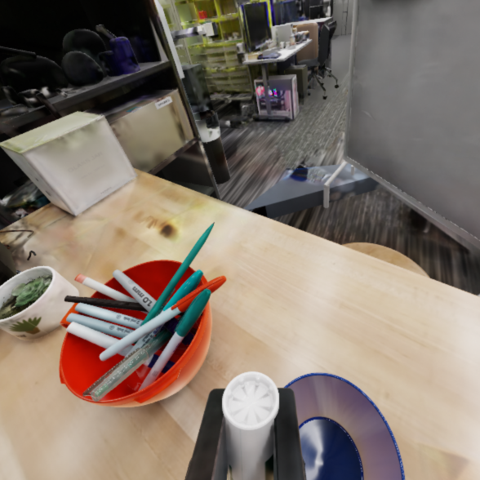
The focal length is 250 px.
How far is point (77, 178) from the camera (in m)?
0.507
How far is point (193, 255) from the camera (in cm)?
27.7
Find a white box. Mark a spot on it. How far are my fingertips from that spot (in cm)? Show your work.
Where the fingertips would meet: pixel (252, 413), depth ≈ 8.4 cm
White box: pixel (55, 149), depth ≈ 46.4 cm
Forward = object depth − fingertip depth = 46.4 − 8.4 = 38.0 cm
Right of the fingertips ≈ -39.5 cm
Down from the fingertips ≈ -18.1 cm
Distance = √(forward² + right² + down²) = √(38.0² + (-39.5)² + (-18.1)²) = 57.7 cm
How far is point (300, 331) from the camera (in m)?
0.287
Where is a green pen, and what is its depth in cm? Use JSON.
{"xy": [176, 279], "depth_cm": 26.5}
